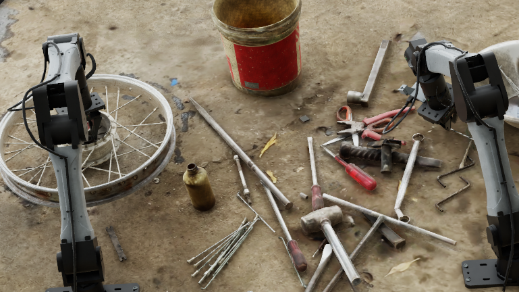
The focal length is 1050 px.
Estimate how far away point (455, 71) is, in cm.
208.9
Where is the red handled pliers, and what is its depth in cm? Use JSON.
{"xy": [359, 129], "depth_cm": 254.0}
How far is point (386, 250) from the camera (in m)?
2.266
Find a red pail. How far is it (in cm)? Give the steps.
Location: (273, 34)
Endpoints: (221, 38), (299, 37)
Size in the image = sqrt((299 - 221)^2 + (38 - 37)^2) = 78 px
True size: about 19.3 cm
Distance from the camera = focal length * true size / size in the image = 1050 * 19.3 / 78 = 259.8 cm
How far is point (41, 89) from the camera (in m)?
2.098
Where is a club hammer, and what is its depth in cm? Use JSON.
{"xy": [311, 222], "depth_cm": 229.3}
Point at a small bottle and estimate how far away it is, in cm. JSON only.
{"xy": [205, 193], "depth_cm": 235.7}
